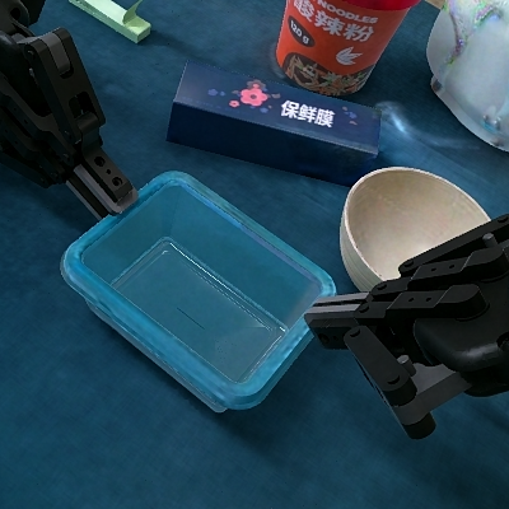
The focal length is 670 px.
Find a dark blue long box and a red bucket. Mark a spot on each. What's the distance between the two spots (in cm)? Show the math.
Dark blue long box: at (330, 125), depth ≈ 52.2 cm
Red bucket: at (321, 43), depth ≈ 56.0 cm
Gap across the image ≈ 7.6 cm
Depth gap = 56.0 − 52.2 = 3.8 cm
Total distance = √(gap across the image² + depth gap²) = √(7.6² + 3.8²) = 8.5 cm
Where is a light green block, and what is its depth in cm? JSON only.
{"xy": [110, 9], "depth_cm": 59.2}
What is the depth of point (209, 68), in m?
0.528
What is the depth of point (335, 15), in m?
0.533
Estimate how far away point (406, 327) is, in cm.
28.8
